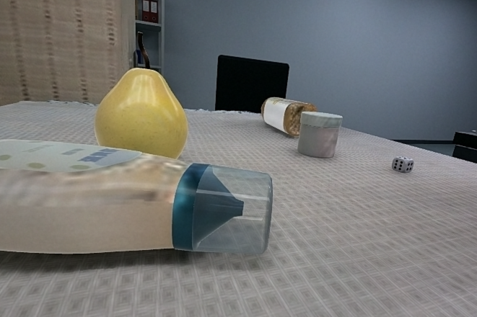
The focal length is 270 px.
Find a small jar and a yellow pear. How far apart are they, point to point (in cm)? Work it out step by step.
Small jar: pixel (309, 145), depth ≈ 33.8 cm
Yellow pear: pixel (137, 114), depth ≈ 20.3 cm
Difference across the image ≈ 15.8 cm
Depth difference = 33.8 - 20.3 = 13.5 cm
Total distance = √(difference across the image² + depth difference²) = √(15.8² + 13.5²) = 20.8 cm
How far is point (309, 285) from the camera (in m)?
0.119
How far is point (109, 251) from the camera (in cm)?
11.8
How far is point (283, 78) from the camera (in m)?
1.655
